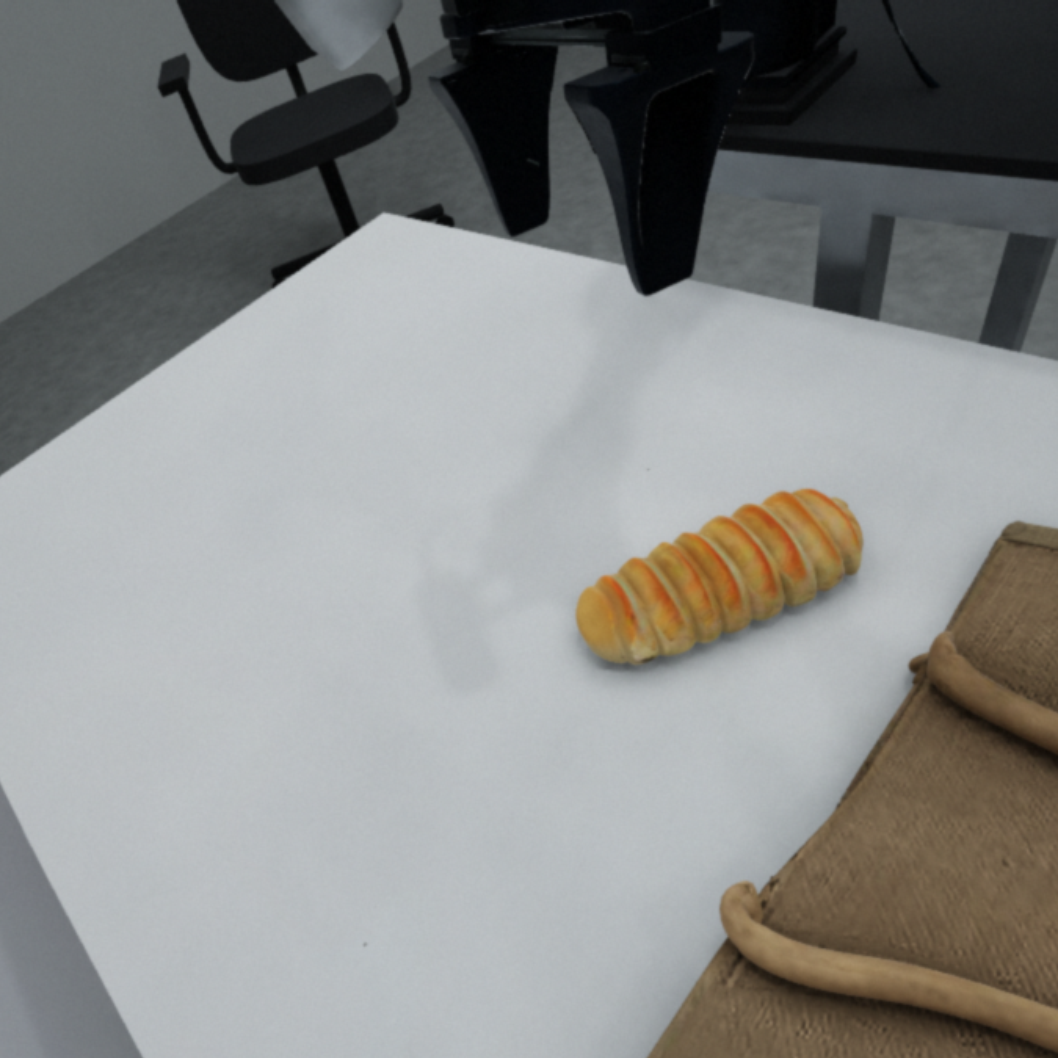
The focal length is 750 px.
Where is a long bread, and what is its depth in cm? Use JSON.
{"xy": [740, 563], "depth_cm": 40.0}
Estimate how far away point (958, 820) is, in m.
0.29
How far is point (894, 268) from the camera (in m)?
1.76
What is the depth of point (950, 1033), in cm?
24.8
